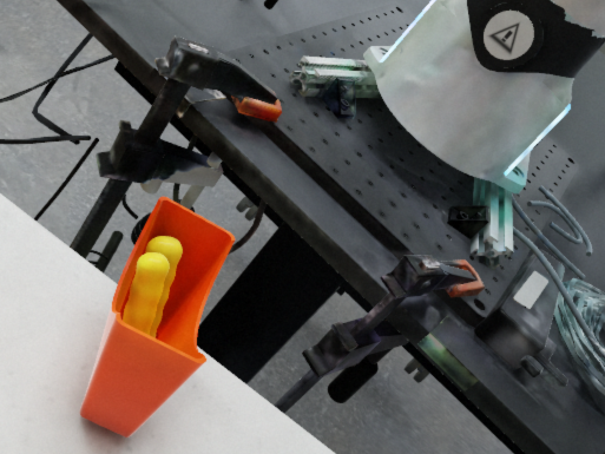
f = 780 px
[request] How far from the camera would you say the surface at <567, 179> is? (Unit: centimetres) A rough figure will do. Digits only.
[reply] 92
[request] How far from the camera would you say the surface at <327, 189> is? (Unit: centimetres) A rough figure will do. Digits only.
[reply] 62
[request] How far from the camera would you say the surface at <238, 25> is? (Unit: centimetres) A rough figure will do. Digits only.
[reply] 74
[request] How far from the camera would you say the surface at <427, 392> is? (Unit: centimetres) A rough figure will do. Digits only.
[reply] 194
